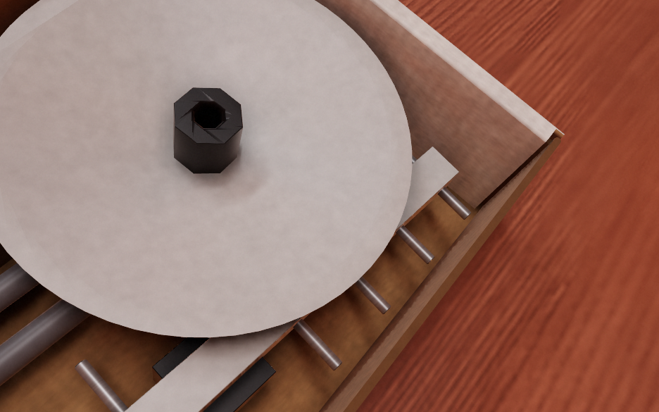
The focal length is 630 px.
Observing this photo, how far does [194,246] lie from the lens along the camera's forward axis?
0.193 metres

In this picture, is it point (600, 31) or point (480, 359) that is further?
point (600, 31)

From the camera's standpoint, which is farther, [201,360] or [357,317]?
[357,317]

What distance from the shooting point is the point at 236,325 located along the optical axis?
179 mm

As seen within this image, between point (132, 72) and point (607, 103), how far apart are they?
0.232 m

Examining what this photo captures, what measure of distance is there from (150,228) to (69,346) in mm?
52

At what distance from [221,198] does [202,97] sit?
0.033 m

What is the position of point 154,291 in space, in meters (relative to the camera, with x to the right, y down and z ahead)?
(-0.049, 0.024, 0.179)

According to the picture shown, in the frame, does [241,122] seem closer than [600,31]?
Yes

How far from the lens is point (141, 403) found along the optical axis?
17.7 centimetres

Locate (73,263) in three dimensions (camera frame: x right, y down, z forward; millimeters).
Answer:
(-71, 16, 177)

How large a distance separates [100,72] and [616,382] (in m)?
0.227

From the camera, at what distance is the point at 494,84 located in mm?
226

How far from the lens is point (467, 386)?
238mm

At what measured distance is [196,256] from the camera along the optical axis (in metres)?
0.191

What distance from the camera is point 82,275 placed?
0.175 meters

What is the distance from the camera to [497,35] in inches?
12.69
